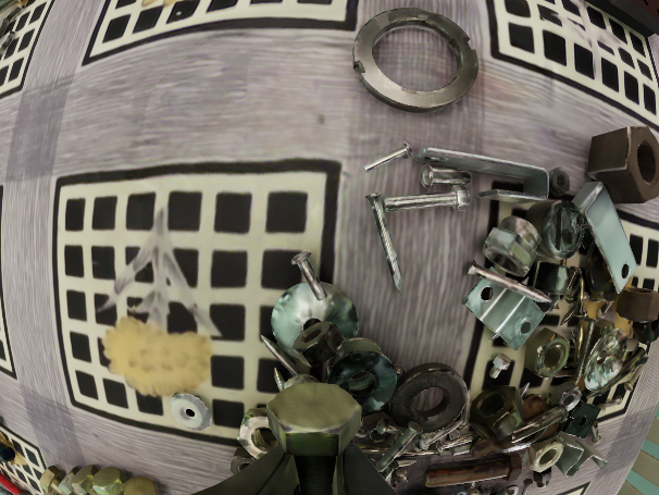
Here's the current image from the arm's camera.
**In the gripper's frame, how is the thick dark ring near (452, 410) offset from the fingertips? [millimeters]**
right: 52mm, down: 11mm, forward: 40mm

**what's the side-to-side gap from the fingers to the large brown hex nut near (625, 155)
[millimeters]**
right: 119mm

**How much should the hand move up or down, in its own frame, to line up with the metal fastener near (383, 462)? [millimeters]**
down: 30mm

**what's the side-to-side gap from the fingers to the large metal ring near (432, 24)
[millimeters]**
right: 42mm

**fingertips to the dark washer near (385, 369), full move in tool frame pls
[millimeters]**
right: 23mm, up: 11mm, forward: 38mm

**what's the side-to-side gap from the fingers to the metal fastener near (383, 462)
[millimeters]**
right: 24mm

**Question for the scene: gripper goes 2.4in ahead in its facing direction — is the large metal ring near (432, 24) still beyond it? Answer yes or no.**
no

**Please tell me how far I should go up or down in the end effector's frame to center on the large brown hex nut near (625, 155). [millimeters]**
up: 91mm

